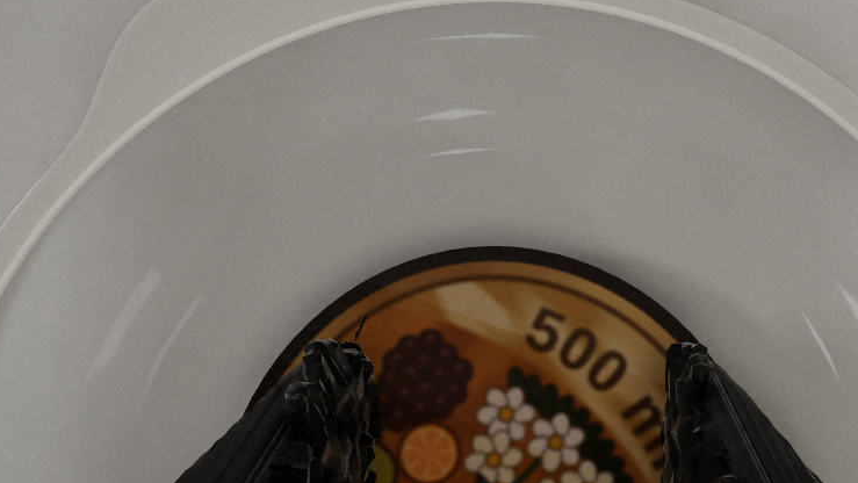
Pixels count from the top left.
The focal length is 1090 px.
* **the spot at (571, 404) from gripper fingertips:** 32 mm.
